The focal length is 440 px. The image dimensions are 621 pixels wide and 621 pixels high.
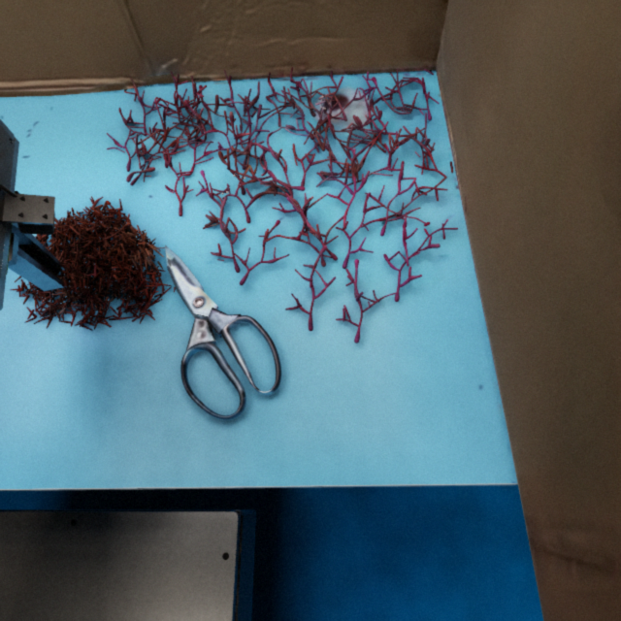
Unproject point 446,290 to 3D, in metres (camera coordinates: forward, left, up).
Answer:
(0.464, -0.144, 0.021)

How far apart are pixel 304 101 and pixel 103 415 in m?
0.453

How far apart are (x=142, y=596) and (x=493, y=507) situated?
79.4 cm

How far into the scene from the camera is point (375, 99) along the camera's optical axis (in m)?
0.577

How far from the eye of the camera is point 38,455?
16.33 inches

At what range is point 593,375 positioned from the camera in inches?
10.38

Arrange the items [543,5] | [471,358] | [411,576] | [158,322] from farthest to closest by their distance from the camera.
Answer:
[411,576] → [158,322] → [471,358] → [543,5]

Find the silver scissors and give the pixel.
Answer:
(205, 319)

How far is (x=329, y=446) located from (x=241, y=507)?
2.540ft

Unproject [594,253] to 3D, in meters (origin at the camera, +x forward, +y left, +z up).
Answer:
(0.260, -0.168, 0.034)

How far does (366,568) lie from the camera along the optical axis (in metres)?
1.007

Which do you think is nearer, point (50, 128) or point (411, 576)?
point (50, 128)

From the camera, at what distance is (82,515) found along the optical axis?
2.244ft

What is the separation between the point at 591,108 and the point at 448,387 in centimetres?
25.6

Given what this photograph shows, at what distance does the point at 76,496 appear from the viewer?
1096 millimetres

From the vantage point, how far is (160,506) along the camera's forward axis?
107.8cm

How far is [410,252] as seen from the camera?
0.484 meters

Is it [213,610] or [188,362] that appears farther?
[213,610]

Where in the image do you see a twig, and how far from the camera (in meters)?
[355,166], 0.517 meters
